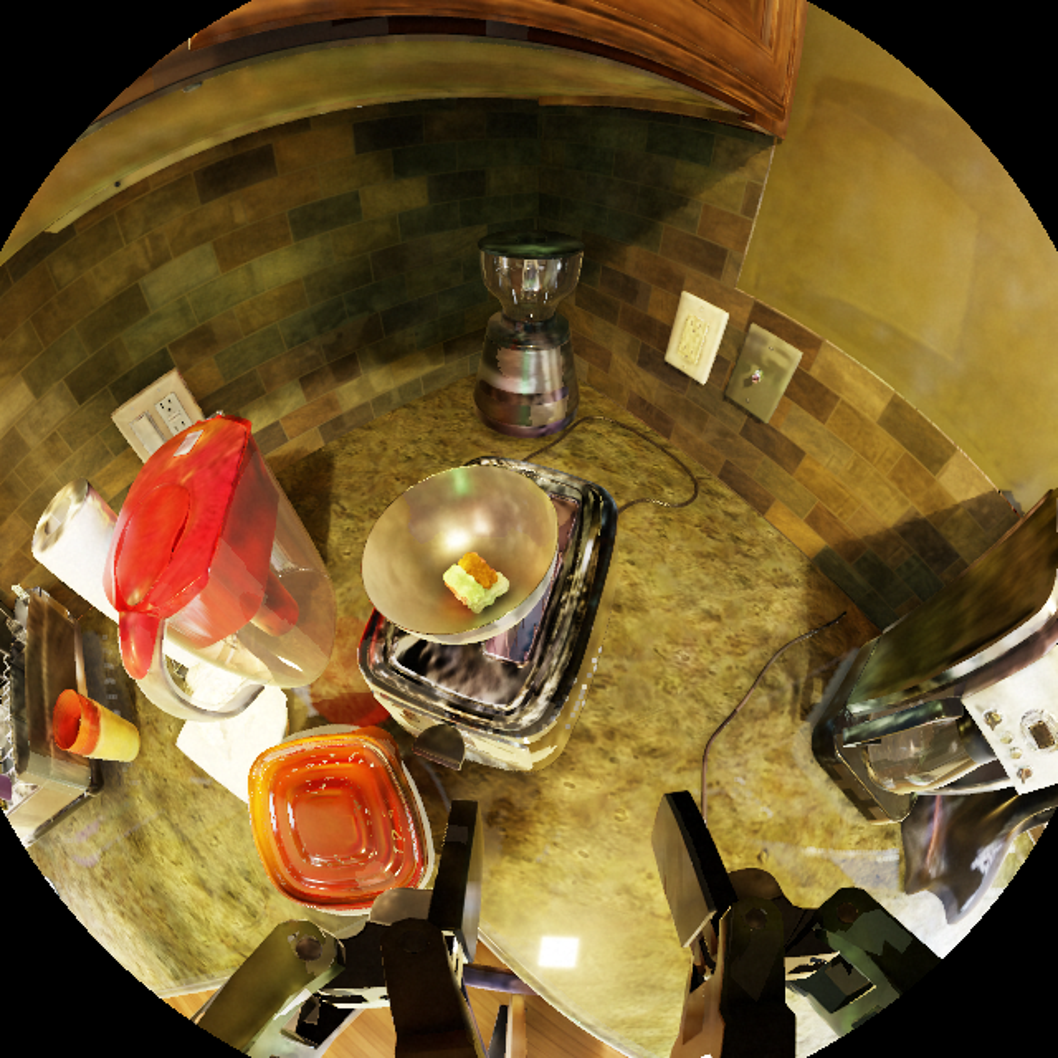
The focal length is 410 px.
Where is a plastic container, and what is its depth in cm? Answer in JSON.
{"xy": [331, 799], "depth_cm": 25.9}
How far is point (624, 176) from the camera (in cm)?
40.8
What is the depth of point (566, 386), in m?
0.597
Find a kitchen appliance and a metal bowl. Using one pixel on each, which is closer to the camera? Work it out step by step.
Kitchen appliance: at (541, 379), depth ≈ 56.7 cm
Metal bowl: at (491, 521), depth ≈ 29.3 cm
Comparison: 29.3 < 56.7
Closer to the camera: metal bowl
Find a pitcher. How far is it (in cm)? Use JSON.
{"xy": [273, 625], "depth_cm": 29.6}
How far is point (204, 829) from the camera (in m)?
0.280
